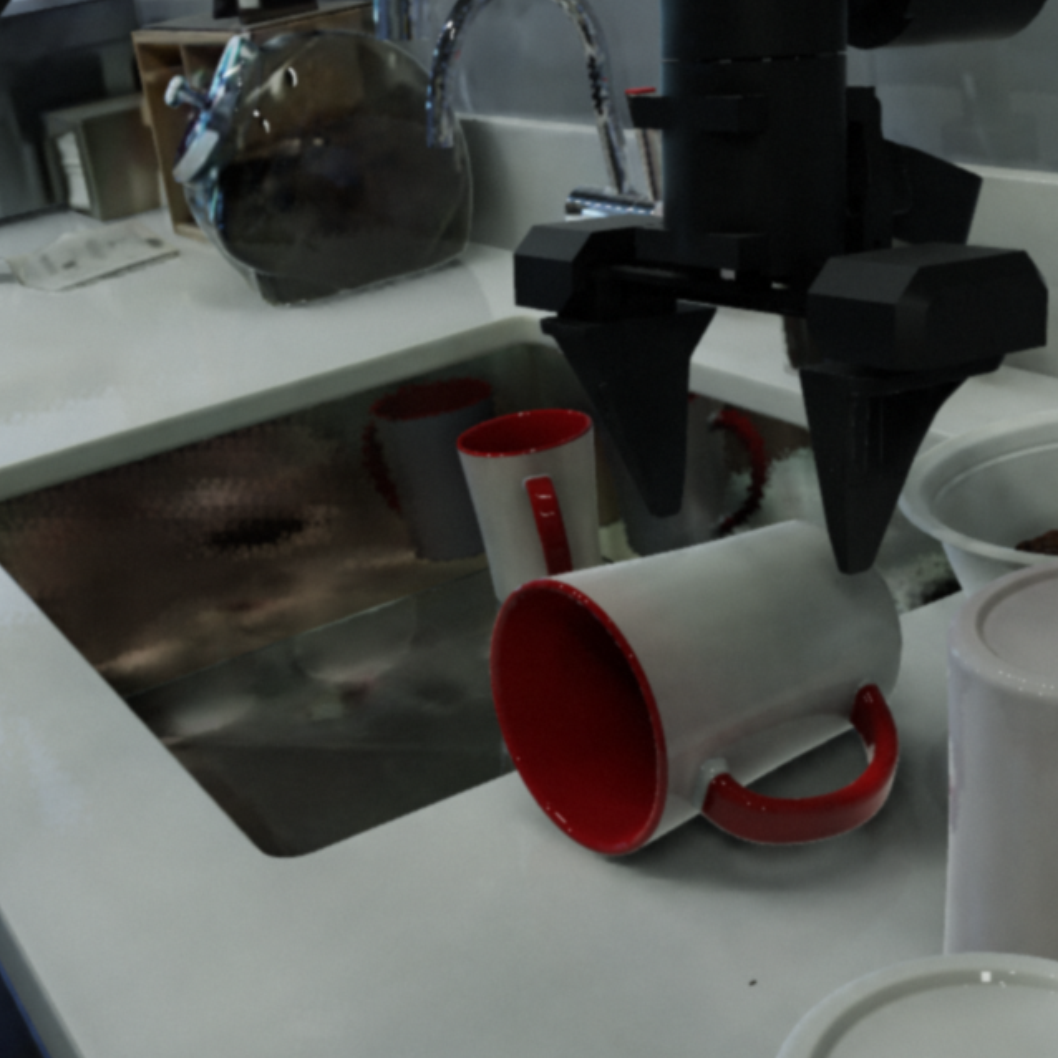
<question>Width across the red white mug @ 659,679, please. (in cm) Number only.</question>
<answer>9.4</answer>
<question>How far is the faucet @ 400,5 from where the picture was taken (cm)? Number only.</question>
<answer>88.8</answer>
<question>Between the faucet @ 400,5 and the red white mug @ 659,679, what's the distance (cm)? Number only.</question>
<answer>46.1</answer>
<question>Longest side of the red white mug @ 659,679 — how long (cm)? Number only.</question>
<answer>13.2</answer>
